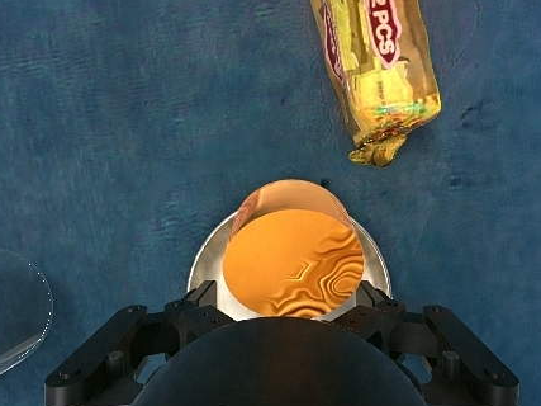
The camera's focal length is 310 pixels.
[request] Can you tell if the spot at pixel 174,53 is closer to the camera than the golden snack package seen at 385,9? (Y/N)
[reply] N
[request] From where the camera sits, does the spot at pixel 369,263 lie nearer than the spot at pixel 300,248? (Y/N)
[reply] N
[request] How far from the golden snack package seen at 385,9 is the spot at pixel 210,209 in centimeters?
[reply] 16.4cm
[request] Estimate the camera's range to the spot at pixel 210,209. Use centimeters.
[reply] 22.1cm
